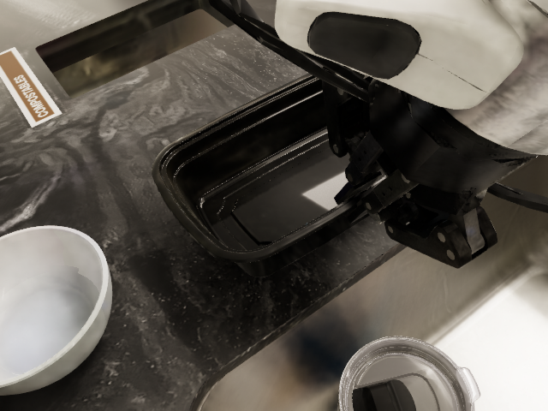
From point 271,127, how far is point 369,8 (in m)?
0.299

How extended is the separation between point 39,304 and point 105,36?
1.417ft

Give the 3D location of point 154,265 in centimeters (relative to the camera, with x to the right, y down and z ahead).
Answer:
(-9.2, 4.6, 38.5)

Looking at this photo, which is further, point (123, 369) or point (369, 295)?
point (369, 295)

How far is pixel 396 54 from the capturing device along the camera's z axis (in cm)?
14.5

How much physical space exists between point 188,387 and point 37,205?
0.230 metres

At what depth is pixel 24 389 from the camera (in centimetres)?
29.2

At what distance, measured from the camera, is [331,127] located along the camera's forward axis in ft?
0.967

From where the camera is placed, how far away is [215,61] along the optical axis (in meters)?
0.560

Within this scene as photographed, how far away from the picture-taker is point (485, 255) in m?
0.466

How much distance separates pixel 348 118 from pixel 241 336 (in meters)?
0.161

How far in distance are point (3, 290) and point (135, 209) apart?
0.116 metres

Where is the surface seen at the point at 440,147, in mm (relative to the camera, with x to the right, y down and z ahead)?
(62, -22, 187)

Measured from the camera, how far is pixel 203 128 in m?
0.408

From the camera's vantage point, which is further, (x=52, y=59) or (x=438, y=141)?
(x=52, y=59)

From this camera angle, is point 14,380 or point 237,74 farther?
point 237,74

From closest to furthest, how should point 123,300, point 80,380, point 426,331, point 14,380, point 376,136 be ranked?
1. point 376,136
2. point 14,380
3. point 80,380
4. point 123,300
5. point 426,331

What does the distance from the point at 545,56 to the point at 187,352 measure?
0.279m

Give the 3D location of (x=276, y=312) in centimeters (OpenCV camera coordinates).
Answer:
(0.1, 7.5, 34.6)

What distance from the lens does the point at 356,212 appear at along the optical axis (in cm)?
32.5

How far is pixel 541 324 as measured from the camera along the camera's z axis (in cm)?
46.8

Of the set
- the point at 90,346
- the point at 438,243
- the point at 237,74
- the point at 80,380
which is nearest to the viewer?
the point at 438,243

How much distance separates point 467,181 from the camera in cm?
20.4
